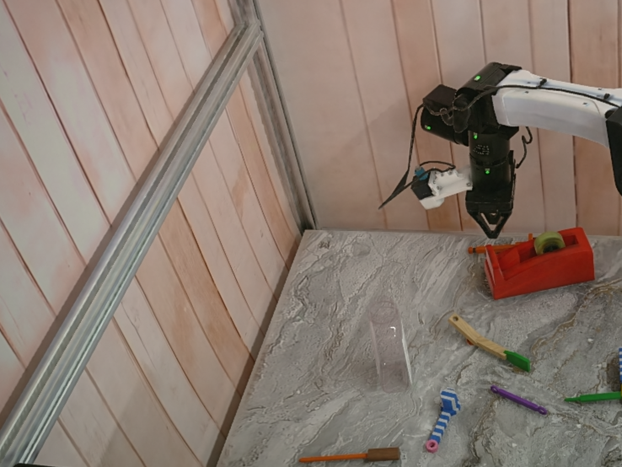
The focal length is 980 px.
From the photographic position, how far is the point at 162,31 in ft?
4.01

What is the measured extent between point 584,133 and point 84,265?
611mm

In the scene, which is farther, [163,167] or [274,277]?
[274,277]

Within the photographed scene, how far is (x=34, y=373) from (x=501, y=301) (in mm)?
706

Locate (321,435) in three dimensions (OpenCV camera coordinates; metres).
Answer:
(0.014, 0.268, 1.316)

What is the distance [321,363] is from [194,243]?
0.26 metres

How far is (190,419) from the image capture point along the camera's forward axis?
132.2 centimetres

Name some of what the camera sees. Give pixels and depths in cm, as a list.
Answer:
- brown orange rod [380,455]: 125.5 cm
- clear plastic bottle [399,377]: 131.2 cm
- wooden stick [500,351]: 133.5 cm
- red tape dispenser [561,270]: 139.6 cm

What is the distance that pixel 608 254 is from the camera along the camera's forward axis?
1443 mm

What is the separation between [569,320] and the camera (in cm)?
136.8

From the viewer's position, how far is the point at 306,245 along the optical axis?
1595 mm

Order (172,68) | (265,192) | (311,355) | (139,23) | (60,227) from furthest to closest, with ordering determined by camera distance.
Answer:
(265,192)
(311,355)
(172,68)
(139,23)
(60,227)

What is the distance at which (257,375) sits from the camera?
4.645 feet

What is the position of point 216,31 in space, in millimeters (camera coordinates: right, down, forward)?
(-130, -278, 1355)

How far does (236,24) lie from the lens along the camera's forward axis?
141.1 cm

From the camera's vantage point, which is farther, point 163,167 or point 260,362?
point 260,362

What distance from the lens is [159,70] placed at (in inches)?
48.15

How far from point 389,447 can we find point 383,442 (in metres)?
0.02
